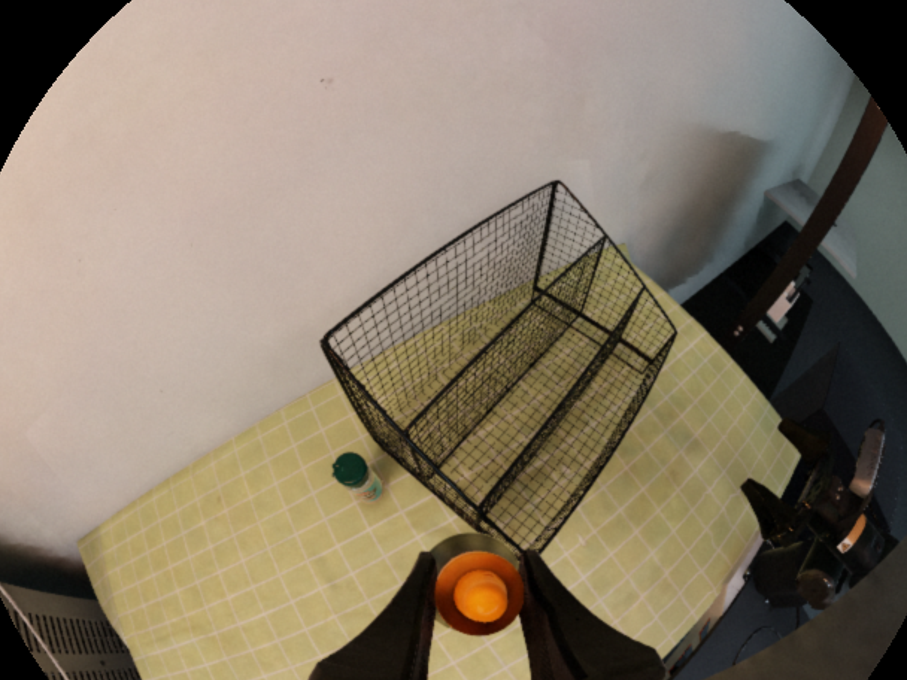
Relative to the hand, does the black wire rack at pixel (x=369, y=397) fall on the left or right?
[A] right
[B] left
B
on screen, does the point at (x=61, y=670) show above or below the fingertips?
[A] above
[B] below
B
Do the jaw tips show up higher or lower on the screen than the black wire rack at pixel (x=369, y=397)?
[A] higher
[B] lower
B
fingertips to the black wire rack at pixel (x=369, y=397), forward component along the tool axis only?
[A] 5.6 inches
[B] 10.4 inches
A
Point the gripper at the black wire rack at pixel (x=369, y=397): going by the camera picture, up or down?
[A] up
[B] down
A
